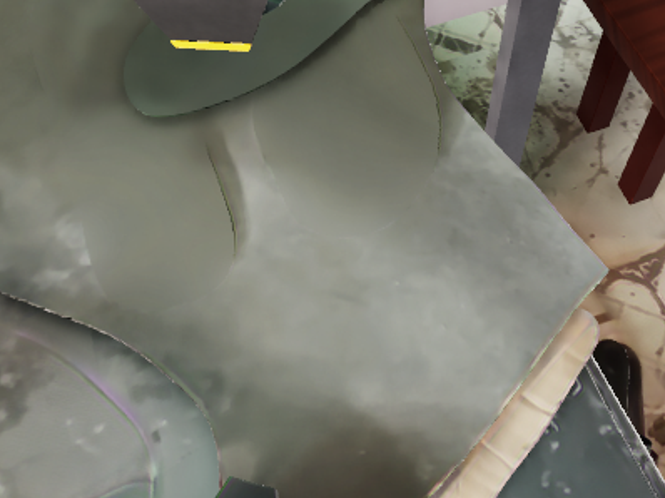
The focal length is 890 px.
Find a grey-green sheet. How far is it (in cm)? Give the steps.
Pixel: (385, 248)
Edges: (72, 320), (454, 95)
Size in pixels = √((454 − 72)² + (320 − 95)²) = 443 px
Physical size ≈ 22.5 cm
Distance = focal length × physical size / size in pixels = 890 × 22.5 / 443 = 45.2 cm
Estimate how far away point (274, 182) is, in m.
0.45
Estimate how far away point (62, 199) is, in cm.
44.7
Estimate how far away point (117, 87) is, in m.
0.48
